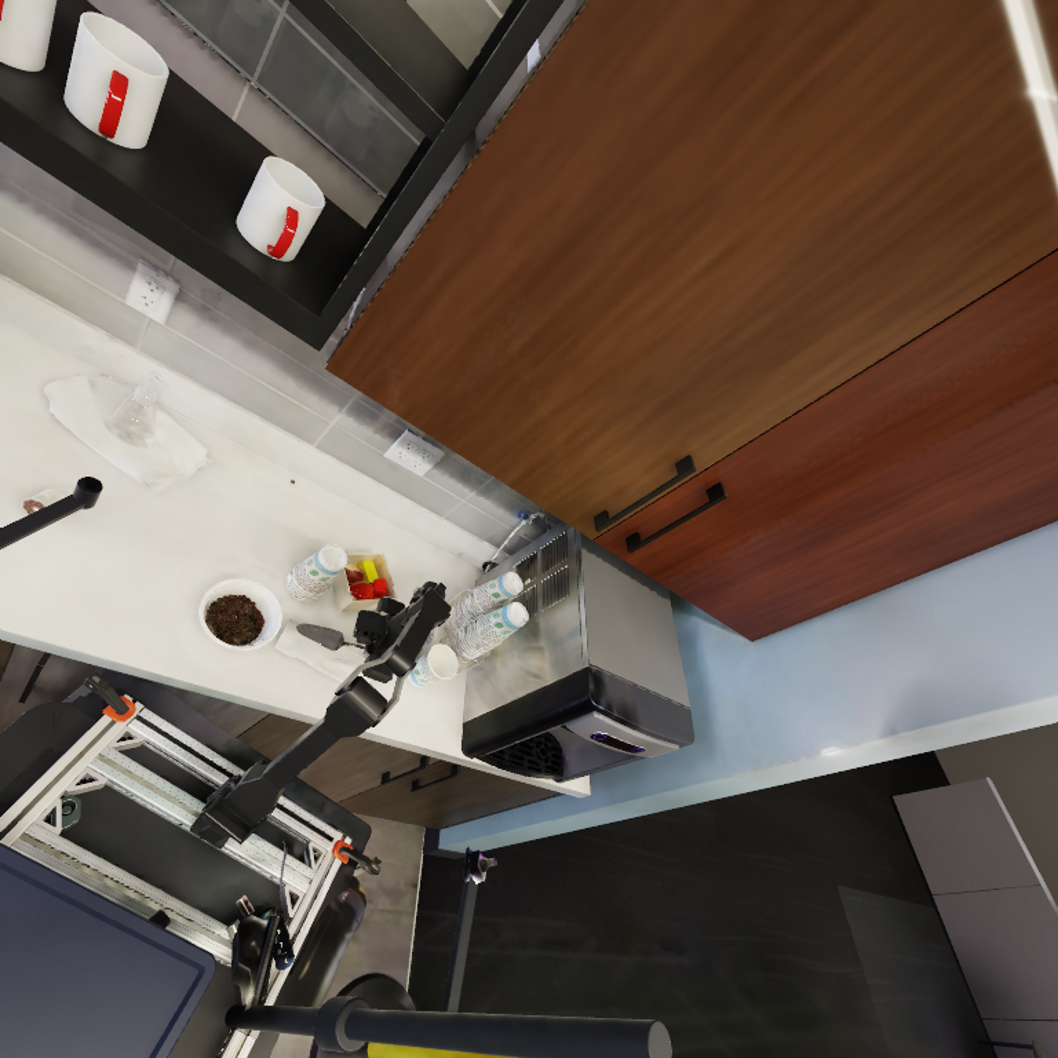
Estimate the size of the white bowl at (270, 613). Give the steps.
True size ~ 14.9 cm
Opposite edges: (240, 578), (240, 649)
Size in pixels = 649 - 578 = 71 px
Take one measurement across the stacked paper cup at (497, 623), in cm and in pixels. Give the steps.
True size ~ 13.2 cm
Opposite edges: (480, 637), (521, 604)
Size in pixels = sqrt((521 - 480)**2 + (637 - 604)**2) = 53 px
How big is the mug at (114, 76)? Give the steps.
True size ~ 12.5 cm
Opposite edges: (96, 134), (130, 29)
Size in pixels = sqrt((130 - 96)**2 + (134 - 29)**2) = 110 px
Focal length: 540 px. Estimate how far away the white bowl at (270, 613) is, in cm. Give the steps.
Distance from the camera = focal length * true size / size in pixels = 540 * 14.9 / 71 = 113.3 cm
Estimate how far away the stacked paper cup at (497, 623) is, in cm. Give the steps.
Distance from the camera = focal length * true size / size in pixels = 540 * 13.2 / 53 = 134.5 cm
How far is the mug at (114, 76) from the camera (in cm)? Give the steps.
Distance from the camera = focal length * true size / size in pixels = 540 * 12.5 / 110 = 61.4 cm
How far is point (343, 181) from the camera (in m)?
0.912
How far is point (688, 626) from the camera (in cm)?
159.8
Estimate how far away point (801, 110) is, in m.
0.559
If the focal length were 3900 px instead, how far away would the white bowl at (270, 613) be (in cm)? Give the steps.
Distance from the camera = focal length * true size / size in pixels = 3900 * 14.9 / 71 = 818.5 cm
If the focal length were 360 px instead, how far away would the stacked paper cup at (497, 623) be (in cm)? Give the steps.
Distance from the camera = focal length * true size / size in pixels = 360 * 13.2 / 53 = 89.7 cm
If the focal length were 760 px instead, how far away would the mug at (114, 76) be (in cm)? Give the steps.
Distance from the camera = focal length * true size / size in pixels = 760 * 12.5 / 110 = 86.4 cm
